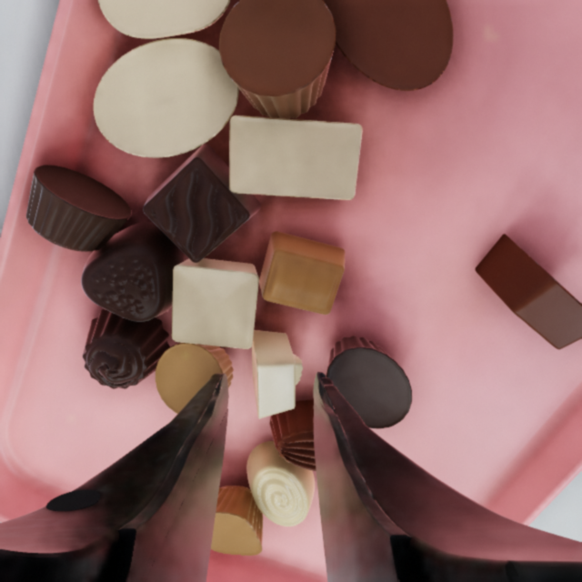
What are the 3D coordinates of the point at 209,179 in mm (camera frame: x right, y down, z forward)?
(-23, -32, 125)

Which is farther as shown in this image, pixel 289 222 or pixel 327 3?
pixel 289 222

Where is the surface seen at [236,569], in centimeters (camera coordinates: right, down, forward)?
(-2.5, 12.7, 20.2)

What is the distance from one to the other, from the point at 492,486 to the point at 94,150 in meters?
0.204

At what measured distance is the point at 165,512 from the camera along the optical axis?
7.0 cm

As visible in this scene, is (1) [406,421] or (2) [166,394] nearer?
(2) [166,394]

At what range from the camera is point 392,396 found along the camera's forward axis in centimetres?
15.5

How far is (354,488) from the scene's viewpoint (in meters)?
0.074

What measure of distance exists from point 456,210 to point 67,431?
17.0 centimetres

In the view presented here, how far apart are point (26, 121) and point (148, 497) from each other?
12.5 centimetres

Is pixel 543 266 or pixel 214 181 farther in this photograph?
pixel 543 266

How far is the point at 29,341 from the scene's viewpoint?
163mm

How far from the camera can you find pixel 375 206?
0.477 feet

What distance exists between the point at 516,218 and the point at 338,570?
118 mm

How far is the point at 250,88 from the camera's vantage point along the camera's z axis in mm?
107

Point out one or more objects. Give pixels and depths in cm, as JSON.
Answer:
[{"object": "brown round chocolate", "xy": [282, 58], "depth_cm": 10.8}, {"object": "dark ribbed square chocolate", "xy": [189, 197], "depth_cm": 12.8}, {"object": "white oval chocolate", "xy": [150, 105], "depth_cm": 12.2}]

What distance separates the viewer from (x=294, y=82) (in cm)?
10.6

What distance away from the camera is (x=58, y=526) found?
5.5 centimetres
